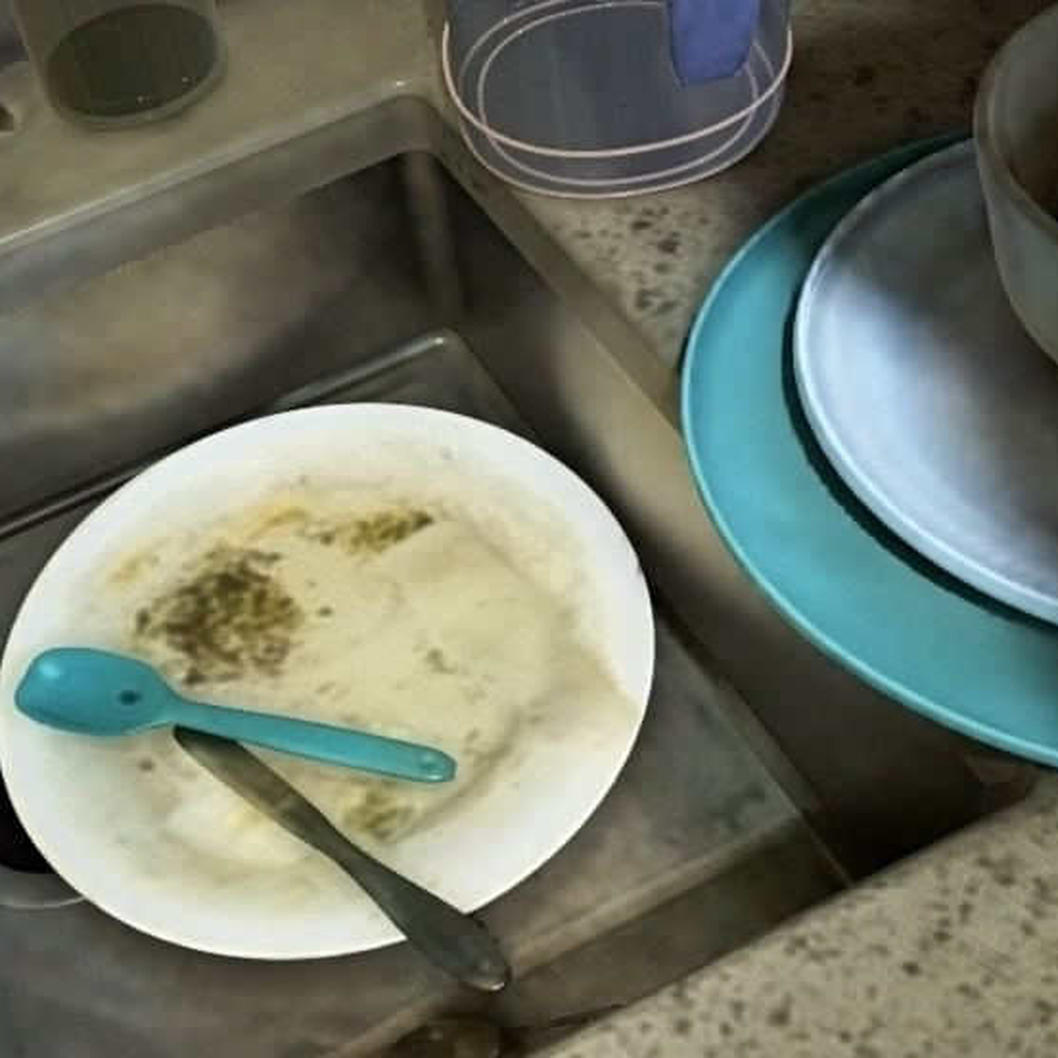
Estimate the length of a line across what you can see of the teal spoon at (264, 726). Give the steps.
Physical span ~ 18.7 cm
Opposite edges: (23, 678), (456, 765)
Apparent span = sqrt((456 - 23)**2 + (765 - 678)**2) = 442 px
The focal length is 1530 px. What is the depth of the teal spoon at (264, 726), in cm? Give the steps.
Distance from the camera = focal length * physical span / apparent span = 1530 * 18.7 / 442 = 64.7 cm
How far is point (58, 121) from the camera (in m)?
0.656
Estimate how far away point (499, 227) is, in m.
0.622
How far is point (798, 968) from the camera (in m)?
0.374
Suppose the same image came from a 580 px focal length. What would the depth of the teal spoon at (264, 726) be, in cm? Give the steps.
Distance from the camera = focal length * physical span / apparent span = 580 * 18.7 / 442 = 24.5 cm
